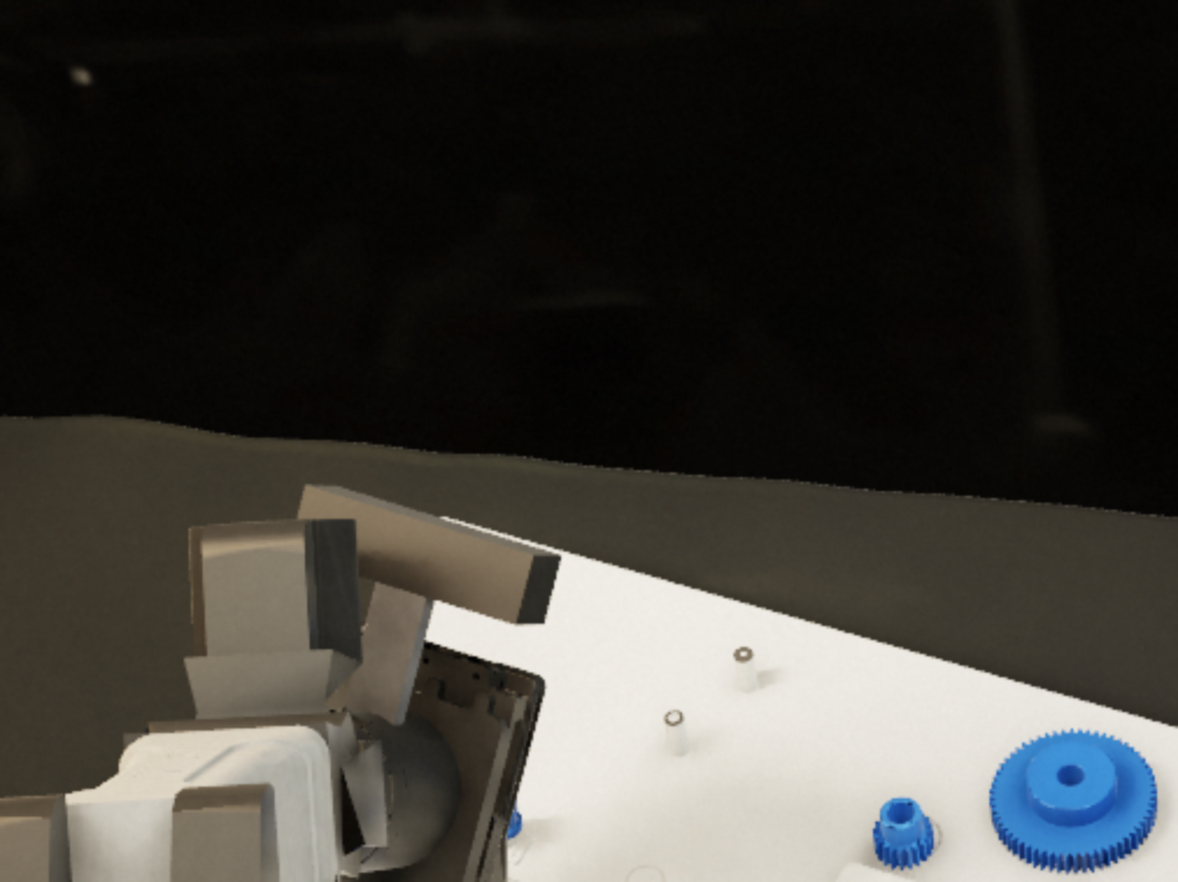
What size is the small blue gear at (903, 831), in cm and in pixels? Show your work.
Physical span: about 2.7 cm
Endpoints: (903, 796), (903, 867)
Span in pixels = 867 - 796 = 71 px
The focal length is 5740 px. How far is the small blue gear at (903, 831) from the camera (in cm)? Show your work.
Depth = focal length * physical span / span in pixels = 5740 * 2.7 / 71 = 218.3 cm
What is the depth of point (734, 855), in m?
2.145
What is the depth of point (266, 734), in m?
1.811
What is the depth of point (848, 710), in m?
2.189
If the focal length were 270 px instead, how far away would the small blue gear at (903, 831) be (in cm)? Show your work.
Depth = focal length * physical span / span in pixels = 270 * 2.7 / 71 = 10.3 cm
